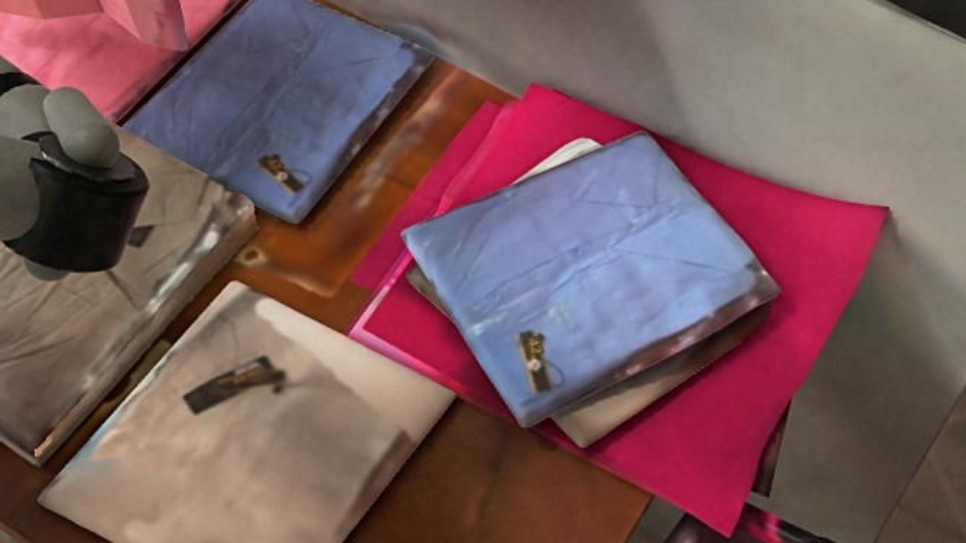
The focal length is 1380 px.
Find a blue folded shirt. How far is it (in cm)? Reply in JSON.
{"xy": [540, 249], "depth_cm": 135.7}
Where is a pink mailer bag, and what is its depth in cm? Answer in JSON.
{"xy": [396, 355], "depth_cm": 131.8}
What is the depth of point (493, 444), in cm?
127.0
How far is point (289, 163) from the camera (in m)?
1.440
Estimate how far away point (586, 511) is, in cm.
123.4
